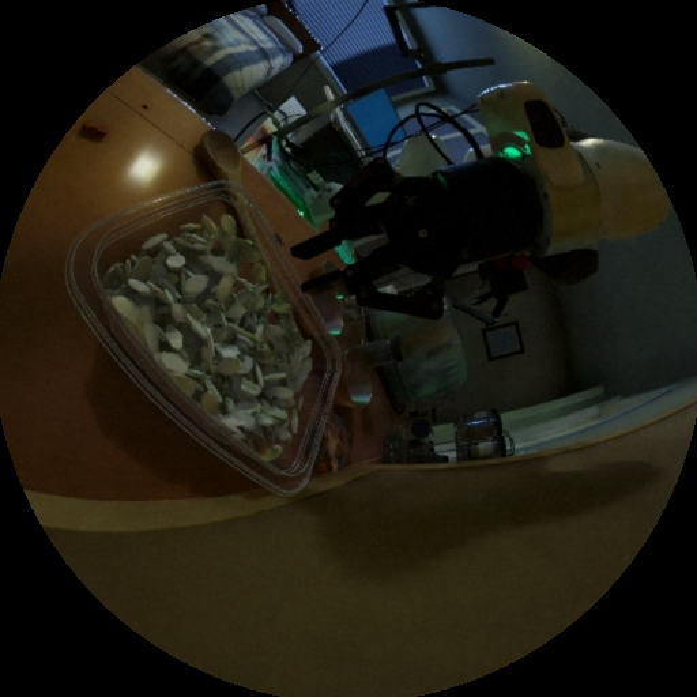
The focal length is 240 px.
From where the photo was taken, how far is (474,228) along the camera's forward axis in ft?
0.383

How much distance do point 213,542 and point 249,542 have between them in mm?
18

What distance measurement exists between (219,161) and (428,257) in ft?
0.819

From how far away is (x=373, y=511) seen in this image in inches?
5.66

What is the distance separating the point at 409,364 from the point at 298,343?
0.346m

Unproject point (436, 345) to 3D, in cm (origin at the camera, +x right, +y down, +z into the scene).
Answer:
(18.1, -0.7, 48.2)

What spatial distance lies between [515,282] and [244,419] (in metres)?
0.243

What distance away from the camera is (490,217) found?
0.111 meters

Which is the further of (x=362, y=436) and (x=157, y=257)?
(x=362, y=436)

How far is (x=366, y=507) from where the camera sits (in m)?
0.154

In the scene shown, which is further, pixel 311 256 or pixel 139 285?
pixel 311 256

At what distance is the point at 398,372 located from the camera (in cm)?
52.8

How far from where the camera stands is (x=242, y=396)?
0.148 metres

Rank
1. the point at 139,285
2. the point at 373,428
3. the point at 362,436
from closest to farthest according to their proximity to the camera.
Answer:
the point at 139,285, the point at 362,436, the point at 373,428

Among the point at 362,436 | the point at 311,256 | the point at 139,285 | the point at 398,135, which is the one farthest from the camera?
the point at 398,135

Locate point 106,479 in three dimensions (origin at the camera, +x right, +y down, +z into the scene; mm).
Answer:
(-139, 75, 76)

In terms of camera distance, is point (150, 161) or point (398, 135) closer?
point (150, 161)

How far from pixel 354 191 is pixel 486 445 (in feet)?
1.391

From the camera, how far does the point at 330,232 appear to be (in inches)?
6.72

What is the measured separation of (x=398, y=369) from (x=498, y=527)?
17.42 inches

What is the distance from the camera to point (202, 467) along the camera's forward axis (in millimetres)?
141

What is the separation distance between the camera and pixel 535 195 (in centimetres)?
9.8

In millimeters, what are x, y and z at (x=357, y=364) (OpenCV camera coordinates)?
(13, 23, 357)
